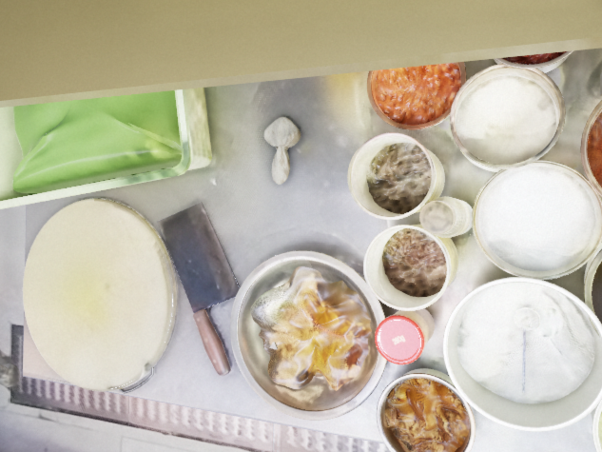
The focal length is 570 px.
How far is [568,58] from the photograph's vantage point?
0.84 meters

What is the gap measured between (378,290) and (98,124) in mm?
570

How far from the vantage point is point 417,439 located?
2.855 ft

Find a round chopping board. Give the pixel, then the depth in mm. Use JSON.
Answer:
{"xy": [99, 304], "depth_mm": 1111}

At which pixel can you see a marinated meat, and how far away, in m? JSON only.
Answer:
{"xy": [304, 325], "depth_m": 0.975}

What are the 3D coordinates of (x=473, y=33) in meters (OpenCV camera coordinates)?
(0.173, -0.196, 0.593)

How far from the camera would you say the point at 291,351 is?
976 millimetres

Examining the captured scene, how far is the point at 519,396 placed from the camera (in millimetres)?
839

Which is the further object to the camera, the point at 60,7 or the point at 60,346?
the point at 60,346

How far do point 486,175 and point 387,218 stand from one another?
18.8 centimetres

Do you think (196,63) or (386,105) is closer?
(196,63)

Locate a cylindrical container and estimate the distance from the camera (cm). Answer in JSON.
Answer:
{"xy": [399, 278], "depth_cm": 89.1}

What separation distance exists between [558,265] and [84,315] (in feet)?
2.79

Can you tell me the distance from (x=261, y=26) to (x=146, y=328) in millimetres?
637

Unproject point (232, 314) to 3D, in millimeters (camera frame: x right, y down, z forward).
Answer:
(-118, 150, 976)

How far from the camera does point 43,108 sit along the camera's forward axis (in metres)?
1.04

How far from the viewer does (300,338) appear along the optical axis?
969 millimetres

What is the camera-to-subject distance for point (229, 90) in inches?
40.31

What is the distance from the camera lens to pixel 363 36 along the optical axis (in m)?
0.63

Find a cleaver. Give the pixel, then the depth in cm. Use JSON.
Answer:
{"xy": [192, 236], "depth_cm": 105.0}

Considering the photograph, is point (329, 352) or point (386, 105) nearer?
point (386, 105)
